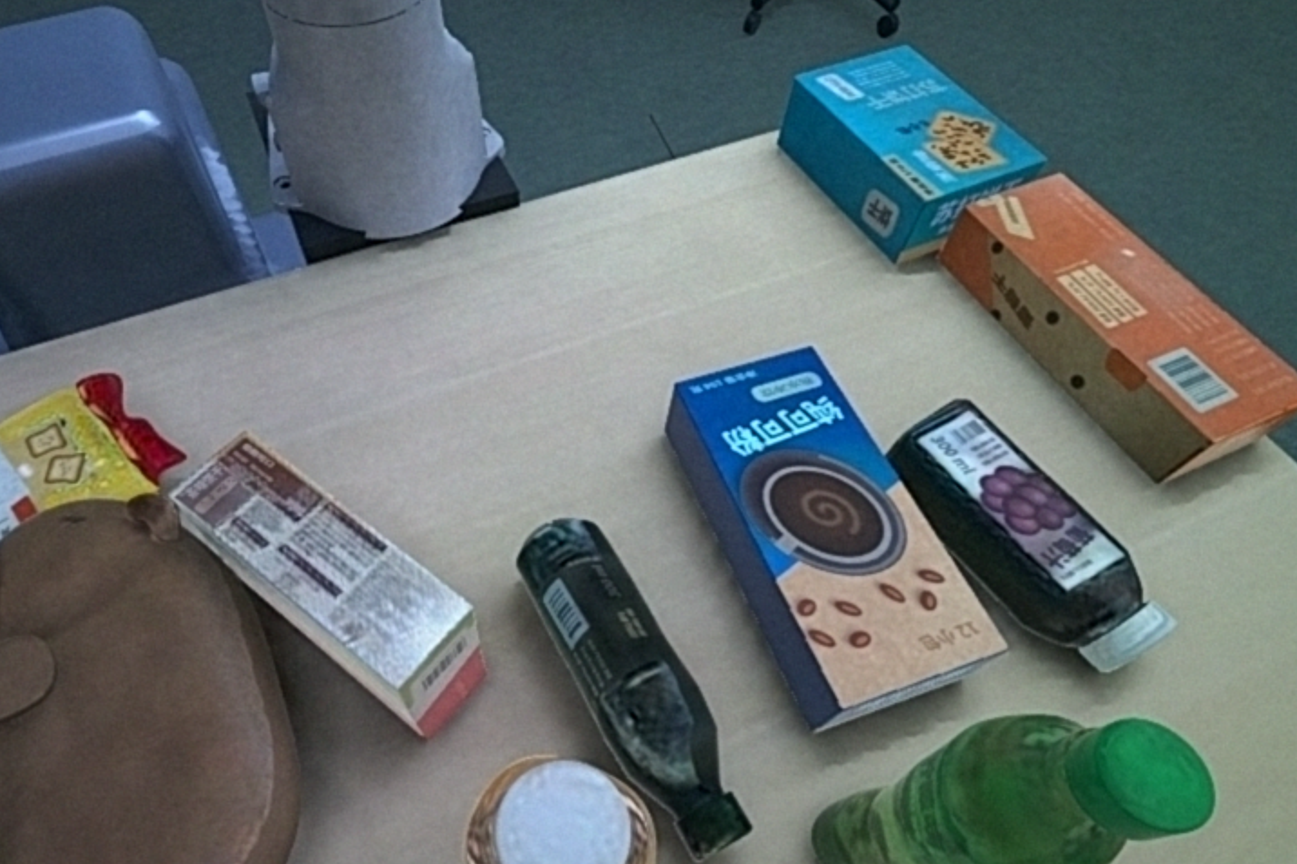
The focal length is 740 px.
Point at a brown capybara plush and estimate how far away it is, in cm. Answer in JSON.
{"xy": [140, 828], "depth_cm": 29.9}
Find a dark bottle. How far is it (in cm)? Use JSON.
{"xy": [609, 611], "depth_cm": 36.3}
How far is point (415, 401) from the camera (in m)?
0.50
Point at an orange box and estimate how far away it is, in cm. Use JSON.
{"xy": [1216, 395], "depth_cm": 44.2}
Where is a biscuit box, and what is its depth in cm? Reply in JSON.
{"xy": [307, 535], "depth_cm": 33.9}
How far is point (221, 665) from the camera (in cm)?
33.6
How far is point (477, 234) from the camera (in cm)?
57.2
